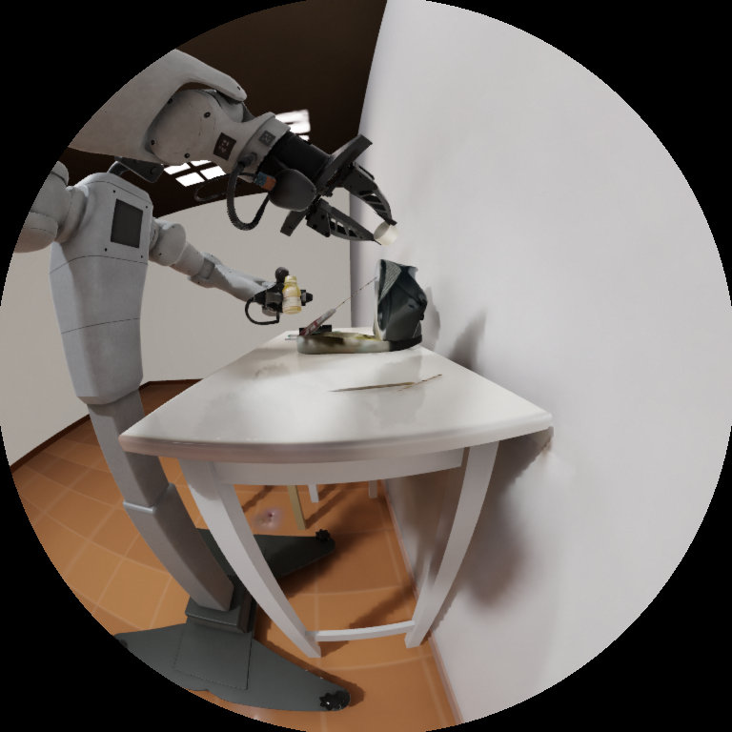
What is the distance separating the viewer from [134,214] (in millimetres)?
281

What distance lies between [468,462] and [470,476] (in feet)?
0.07

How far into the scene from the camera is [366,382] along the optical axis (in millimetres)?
325

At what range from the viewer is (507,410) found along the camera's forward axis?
0.22 meters

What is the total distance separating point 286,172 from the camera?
16.2 cm

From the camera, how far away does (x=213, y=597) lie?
1.402ft

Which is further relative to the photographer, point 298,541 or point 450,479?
point 298,541

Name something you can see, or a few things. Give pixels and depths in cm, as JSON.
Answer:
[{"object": "small yellow bottle", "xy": [293, 297], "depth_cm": 50.3}]

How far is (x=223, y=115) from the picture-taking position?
118 mm

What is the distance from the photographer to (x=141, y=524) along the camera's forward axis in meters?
0.34

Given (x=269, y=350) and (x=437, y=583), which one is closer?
(x=437, y=583)

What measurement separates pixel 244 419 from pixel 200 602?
2.764ft

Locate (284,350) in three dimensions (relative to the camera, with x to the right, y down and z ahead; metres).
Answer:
(-0.195, -0.038, 0.588)

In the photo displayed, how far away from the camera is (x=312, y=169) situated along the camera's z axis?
7.54 inches

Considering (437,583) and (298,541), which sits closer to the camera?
(437,583)

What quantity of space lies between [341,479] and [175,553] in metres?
0.55

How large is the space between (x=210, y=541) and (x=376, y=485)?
2.927 ft

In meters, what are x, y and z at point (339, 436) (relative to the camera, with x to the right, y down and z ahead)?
(-0.020, 0.054, 0.191)
